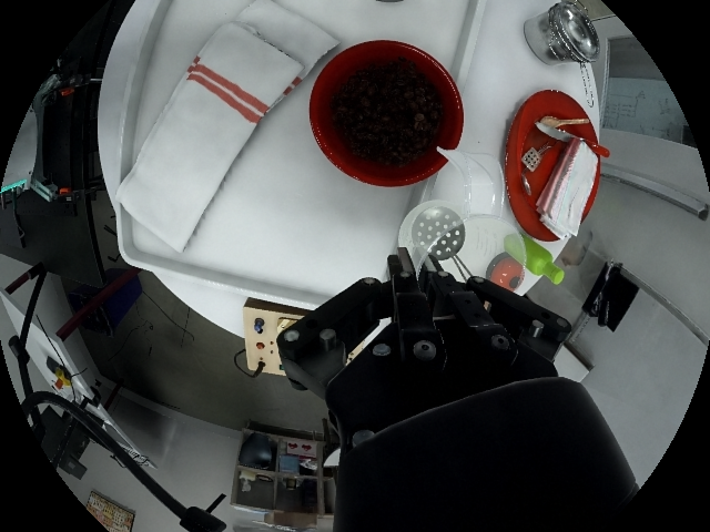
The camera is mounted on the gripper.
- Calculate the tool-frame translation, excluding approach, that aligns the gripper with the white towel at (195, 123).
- 23.7 centimeters left; 12.6 centimeters up
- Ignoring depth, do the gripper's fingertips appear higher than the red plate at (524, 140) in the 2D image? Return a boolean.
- false
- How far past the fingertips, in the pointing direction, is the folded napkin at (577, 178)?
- 16.3 centimeters
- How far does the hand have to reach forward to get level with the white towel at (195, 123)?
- 13.0 centimeters
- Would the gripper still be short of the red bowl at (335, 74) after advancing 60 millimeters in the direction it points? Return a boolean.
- true
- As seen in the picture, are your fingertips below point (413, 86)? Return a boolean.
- true
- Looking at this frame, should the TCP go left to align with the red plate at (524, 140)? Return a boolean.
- false
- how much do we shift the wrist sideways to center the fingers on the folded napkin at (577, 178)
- 32.0 centimeters right
